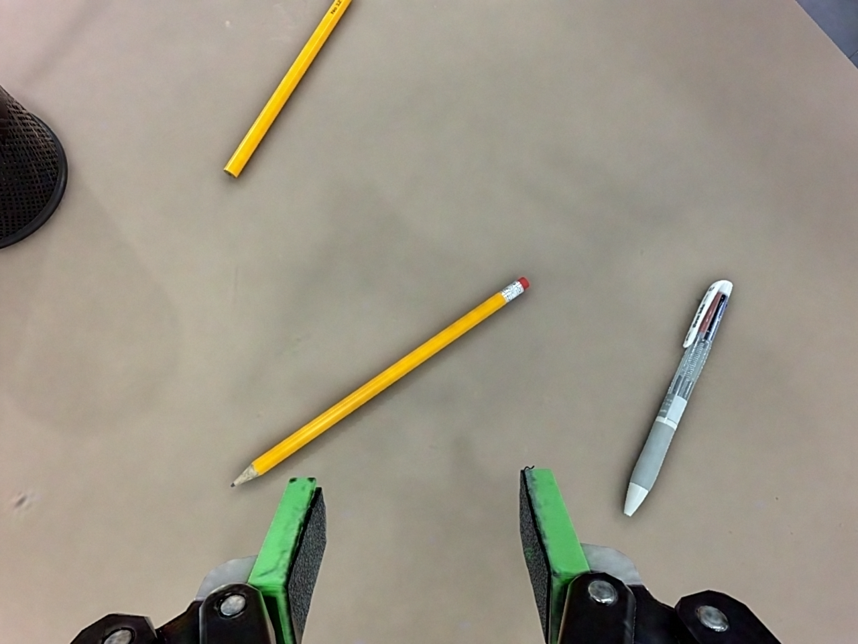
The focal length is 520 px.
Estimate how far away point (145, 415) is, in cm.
25.1
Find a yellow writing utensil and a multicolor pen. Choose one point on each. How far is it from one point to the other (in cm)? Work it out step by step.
Yellow writing utensil: at (322, 422), depth ≈ 25.3 cm
Multicolor pen: at (645, 464), depth ≈ 26.5 cm
Gap across the image ≈ 16.6 cm
Depth gap = 26.5 - 25.3 = 1.2 cm
Total distance = √(gap across the image² + depth gap²) = √(16.6² + 1.2²) = 16.6 cm
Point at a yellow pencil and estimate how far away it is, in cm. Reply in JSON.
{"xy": [259, 132], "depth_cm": 28.1}
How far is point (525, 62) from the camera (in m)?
0.32
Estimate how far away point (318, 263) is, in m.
0.28
